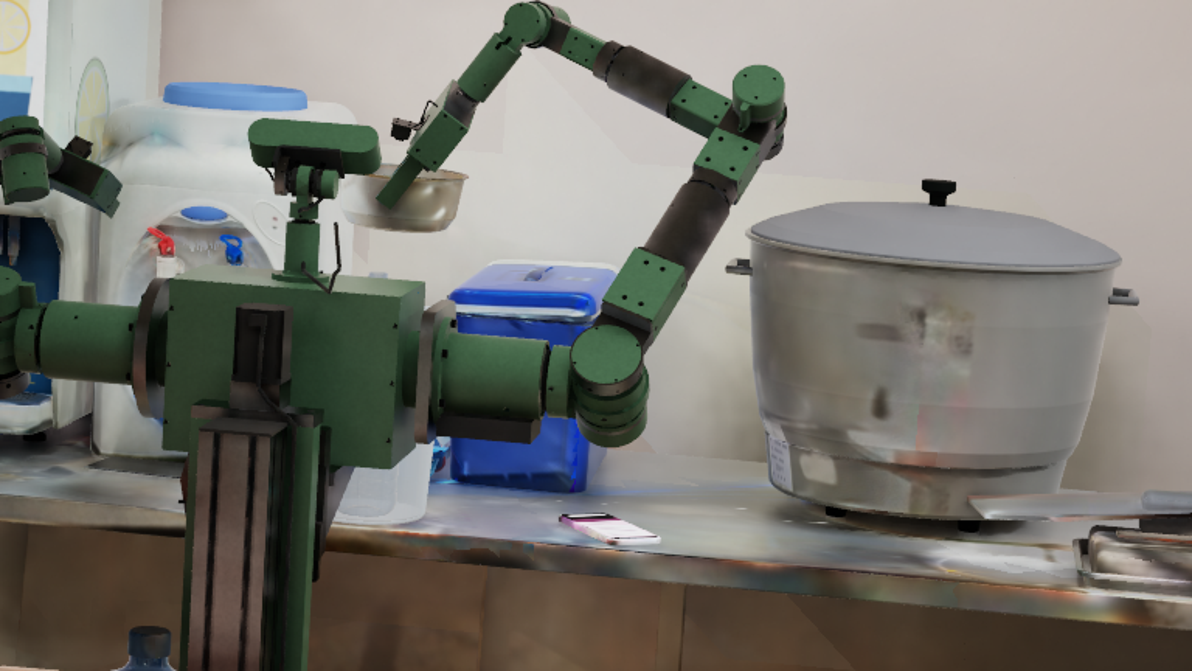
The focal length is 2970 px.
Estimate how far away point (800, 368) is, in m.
4.035
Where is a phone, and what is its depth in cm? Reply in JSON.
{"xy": [618, 533], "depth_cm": 388.6}
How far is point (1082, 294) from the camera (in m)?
4.007
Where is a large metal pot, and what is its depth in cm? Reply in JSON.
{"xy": [838, 375], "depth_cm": 399.0}
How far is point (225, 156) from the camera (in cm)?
415.7
